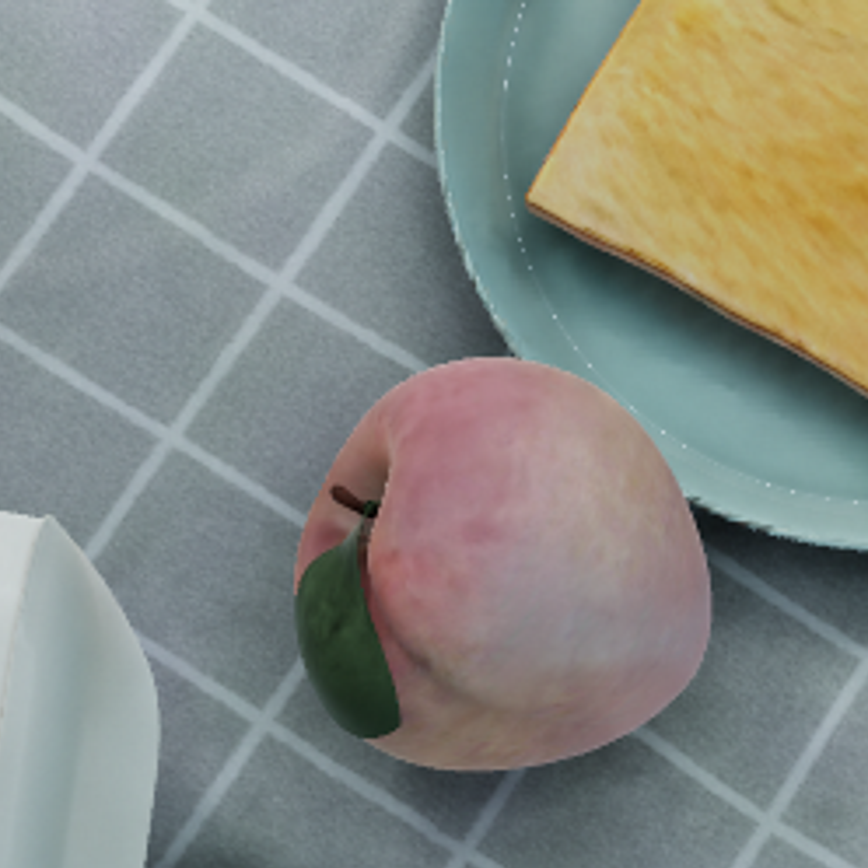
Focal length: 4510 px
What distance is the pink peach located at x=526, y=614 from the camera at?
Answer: Depth: 83.1 centimetres.
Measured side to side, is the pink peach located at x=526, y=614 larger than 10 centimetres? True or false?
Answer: False
